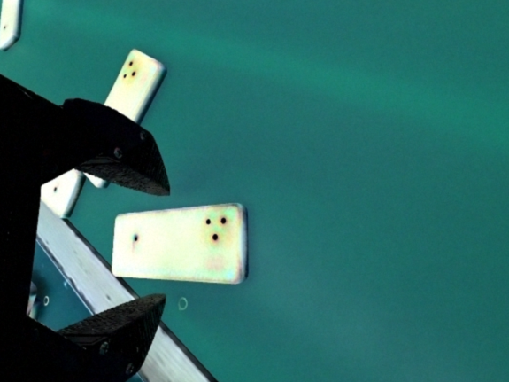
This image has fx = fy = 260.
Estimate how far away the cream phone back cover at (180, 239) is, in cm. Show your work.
True span ≈ 4.9 cm
Edges: (180, 208), (180, 280)
Span in pixels = 280 − 208 = 72 px
Distance = focal length × true span ÷ span in pixels = 260 × 4.9 ÷ 72 = 17.7 cm
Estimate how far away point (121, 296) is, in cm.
20.9
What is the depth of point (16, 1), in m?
0.379
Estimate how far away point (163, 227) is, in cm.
19.0
